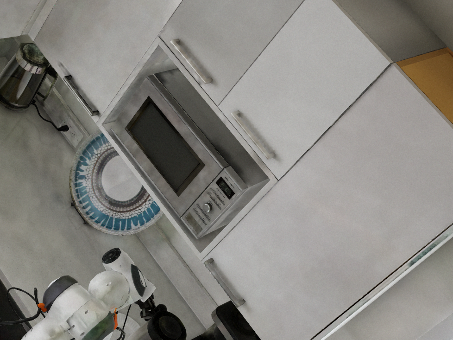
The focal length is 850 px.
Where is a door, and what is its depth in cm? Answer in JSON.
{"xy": [260, 2], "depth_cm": 235.5}
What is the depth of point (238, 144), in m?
2.69
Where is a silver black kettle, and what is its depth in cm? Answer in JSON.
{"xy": [33, 72], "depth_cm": 333.0}
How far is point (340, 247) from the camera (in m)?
2.35
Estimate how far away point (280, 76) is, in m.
2.36
